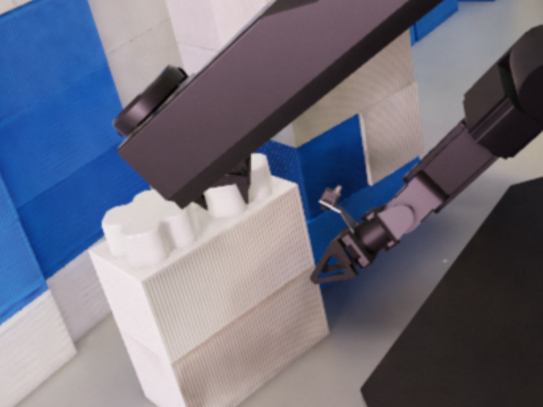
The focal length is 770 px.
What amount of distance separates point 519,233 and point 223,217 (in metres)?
0.430

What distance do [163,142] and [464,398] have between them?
43.3cm

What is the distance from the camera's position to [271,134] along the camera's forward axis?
0.677 m

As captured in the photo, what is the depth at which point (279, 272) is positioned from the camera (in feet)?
4.041

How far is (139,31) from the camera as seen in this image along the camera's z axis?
61.64 inches

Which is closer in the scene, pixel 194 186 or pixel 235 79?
pixel 235 79

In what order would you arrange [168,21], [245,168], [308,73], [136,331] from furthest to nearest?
[168,21]
[136,331]
[245,168]
[308,73]

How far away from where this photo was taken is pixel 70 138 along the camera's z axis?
141.2 cm

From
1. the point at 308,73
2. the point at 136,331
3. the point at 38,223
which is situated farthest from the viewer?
the point at 38,223

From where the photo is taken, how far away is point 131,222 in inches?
43.32

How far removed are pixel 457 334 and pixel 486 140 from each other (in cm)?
30.9

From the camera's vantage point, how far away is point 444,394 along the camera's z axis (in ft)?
2.786

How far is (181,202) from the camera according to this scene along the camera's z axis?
73.7 cm

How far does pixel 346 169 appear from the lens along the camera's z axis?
1423 mm

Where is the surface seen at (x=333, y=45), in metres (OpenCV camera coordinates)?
(0.048, -0.122, 0.603)

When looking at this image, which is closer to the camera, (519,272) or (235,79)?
(235,79)

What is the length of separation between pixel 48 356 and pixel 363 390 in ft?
2.401

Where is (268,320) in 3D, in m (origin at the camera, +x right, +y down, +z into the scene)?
(-0.004, 0.189, 1.243)

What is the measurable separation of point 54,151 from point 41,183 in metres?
0.062

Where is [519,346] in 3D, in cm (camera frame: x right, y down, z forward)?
(28.8, 16.6, 89.0)

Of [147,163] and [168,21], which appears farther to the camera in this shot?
[168,21]

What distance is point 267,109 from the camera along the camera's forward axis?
64.6 centimetres

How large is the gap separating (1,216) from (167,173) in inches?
26.55
